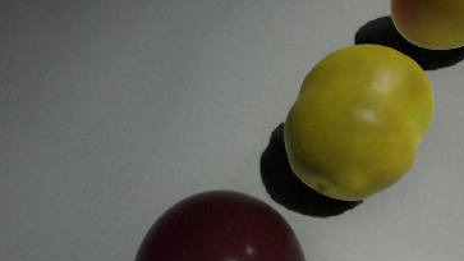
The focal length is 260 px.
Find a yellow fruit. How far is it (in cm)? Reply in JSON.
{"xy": [367, 138], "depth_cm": 7.7}
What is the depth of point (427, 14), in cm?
12.5
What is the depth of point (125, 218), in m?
0.122
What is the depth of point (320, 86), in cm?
8.8
